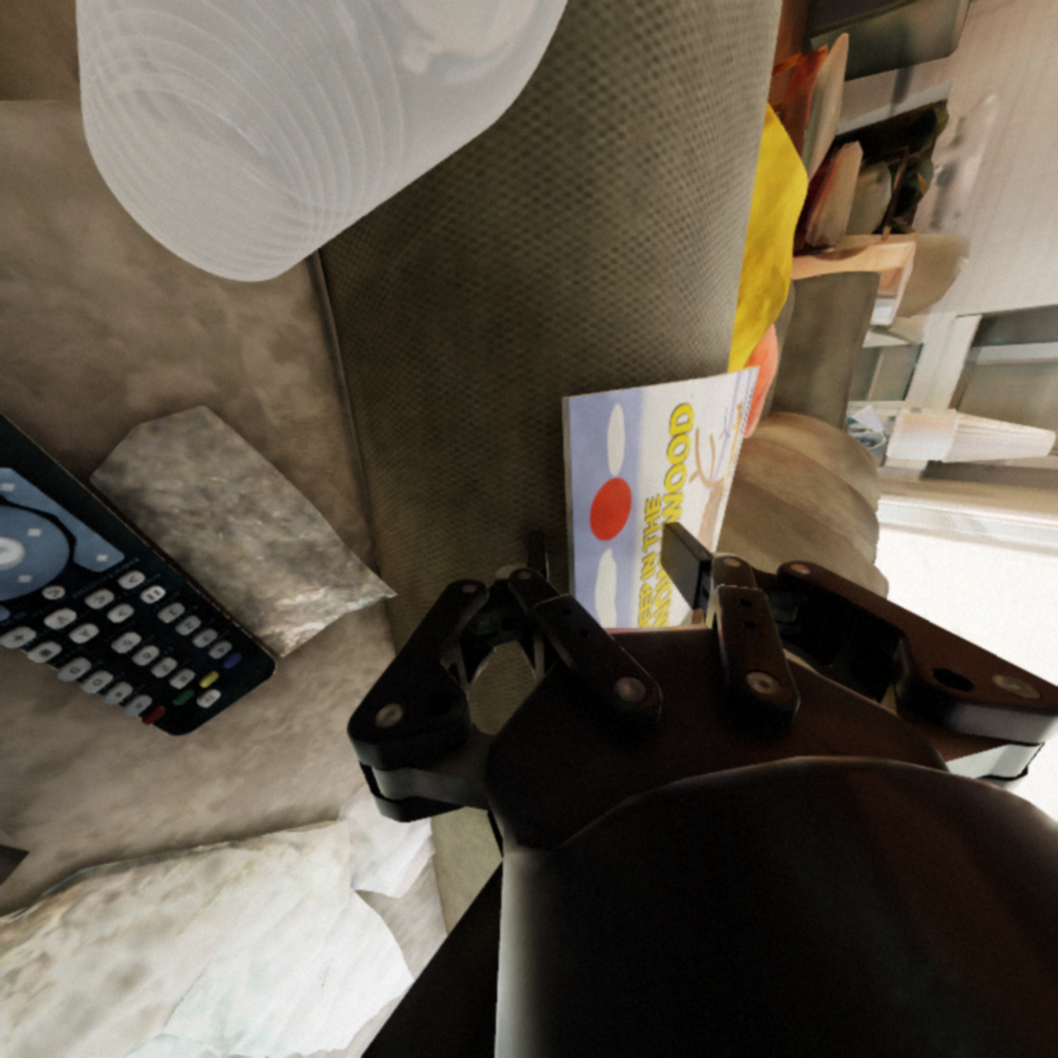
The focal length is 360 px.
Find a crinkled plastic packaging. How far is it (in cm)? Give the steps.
Position in the image: (258, 517)
Endpoints: (198, 583), (291, 483)
Span in pixels = √((291 − 198)² + (583 − 483)²) = 137 px
Physical span ≈ 6.0 cm
Distance = focal length × physical span / span in pixels = 360 × 6.0 / 137 = 15.8 cm
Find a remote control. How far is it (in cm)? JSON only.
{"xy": [62, 590], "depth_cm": 11.9}
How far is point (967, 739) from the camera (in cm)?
7.0
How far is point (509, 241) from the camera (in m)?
0.130
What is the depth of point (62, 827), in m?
0.153
